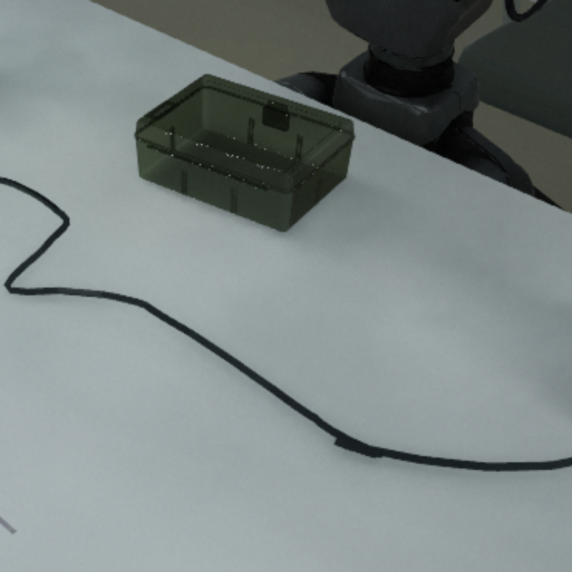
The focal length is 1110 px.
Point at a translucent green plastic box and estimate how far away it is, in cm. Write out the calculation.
Location: (229, 141)
Endpoints: (138, 119), (339, 183)
Size in the image = √((339 - 138)² + (183 - 119)²) = 211 px
Real size ≈ 18.6 cm
Depth = focal length × real size / size in the image = 1110 × 18.6 / 211 = 97.8 cm
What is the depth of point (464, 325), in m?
0.856
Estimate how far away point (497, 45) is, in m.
1.804
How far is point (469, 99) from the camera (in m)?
1.160
